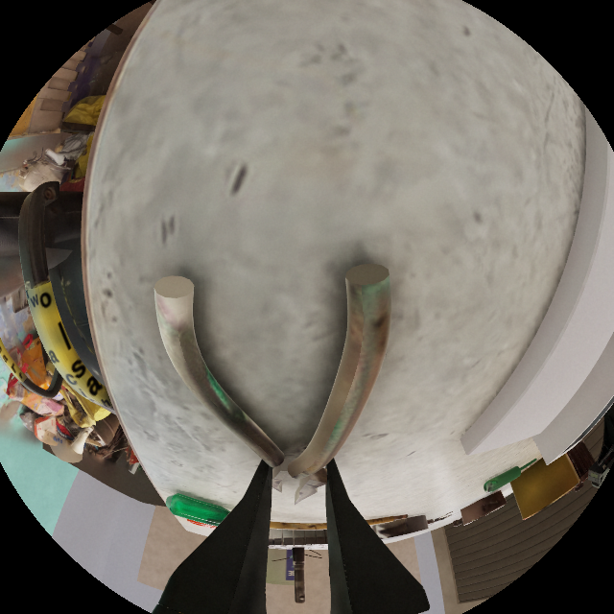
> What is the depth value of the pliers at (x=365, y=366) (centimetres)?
Roughly 5.2 centimetres.
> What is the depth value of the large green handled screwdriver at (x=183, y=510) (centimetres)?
Roughly 14.1 centimetres.
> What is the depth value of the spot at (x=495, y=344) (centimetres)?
Roughly 6.6 centimetres.
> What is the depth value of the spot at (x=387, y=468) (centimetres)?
Roughly 11.0 centimetres.
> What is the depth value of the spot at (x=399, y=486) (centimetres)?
Roughly 13.2 centimetres.
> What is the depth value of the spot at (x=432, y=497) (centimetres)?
Roughly 17.0 centimetres.
